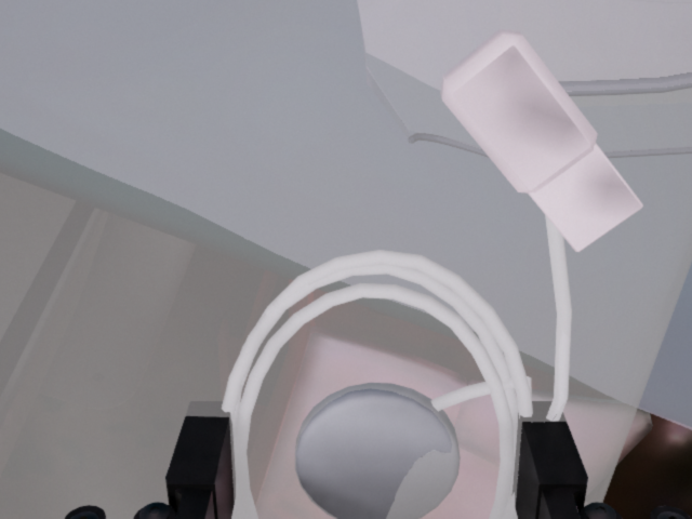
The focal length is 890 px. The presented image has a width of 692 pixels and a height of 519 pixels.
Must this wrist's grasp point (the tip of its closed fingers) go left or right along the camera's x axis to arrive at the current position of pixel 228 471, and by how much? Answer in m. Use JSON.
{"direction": "left", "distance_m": 0.024}

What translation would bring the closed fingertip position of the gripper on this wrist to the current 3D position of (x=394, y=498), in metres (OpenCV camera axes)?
(0.004, 0.008, 0.002)

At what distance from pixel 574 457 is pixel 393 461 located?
0.102 feet

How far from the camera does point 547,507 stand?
0.431 ft

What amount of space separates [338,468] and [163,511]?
0.034m

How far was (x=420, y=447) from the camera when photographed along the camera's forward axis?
5.95 inches

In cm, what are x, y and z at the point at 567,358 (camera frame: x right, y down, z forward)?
(3.6, 1.6, 14.3)

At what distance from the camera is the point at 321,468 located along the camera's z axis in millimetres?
154

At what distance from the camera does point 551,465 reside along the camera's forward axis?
138 mm

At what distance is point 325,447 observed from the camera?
0.497 feet

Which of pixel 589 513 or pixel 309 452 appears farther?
pixel 309 452

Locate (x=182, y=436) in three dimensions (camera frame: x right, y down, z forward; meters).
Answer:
(-0.027, 0.029, 0.145)

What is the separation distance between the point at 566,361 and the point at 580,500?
0.85 inches

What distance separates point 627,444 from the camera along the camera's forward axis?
0.817 meters

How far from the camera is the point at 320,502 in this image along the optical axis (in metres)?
0.156

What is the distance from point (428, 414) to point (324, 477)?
0.022 m

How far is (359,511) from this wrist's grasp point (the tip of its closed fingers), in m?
0.012

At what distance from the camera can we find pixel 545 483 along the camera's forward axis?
13.4cm

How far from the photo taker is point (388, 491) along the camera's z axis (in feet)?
0.511

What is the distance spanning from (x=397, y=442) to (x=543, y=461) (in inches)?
1.00

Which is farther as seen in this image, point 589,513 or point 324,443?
point 324,443

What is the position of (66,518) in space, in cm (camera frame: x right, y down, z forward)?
(-4.1, 3.8, 13.1)
